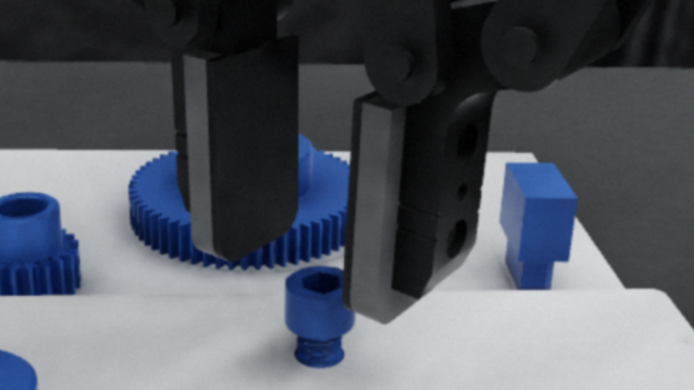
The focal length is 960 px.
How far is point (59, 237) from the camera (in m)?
0.215
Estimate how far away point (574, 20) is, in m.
0.116
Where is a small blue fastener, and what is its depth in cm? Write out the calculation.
Position in the image: (323, 313)
Edge pixels: (305, 268), (334, 365)
Span in the image = √((334 - 305)² + (365 - 268)²) = 101 px
True span ≈ 1.8 cm
Distance from the camera = focal length × true span / span in the image = 960 × 1.8 / 101 = 17.1 cm
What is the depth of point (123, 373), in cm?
16.8
